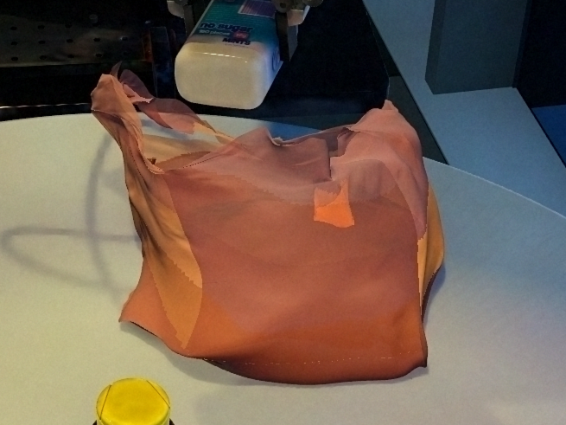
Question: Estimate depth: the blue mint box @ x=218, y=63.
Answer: 939 millimetres

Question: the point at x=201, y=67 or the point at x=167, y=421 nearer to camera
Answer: the point at x=167, y=421

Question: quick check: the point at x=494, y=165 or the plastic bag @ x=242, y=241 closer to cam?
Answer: the plastic bag @ x=242, y=241

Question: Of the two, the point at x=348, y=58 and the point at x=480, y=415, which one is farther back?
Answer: the point at x=348, y=58

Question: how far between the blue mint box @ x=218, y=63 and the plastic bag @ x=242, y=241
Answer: 113 millimetres

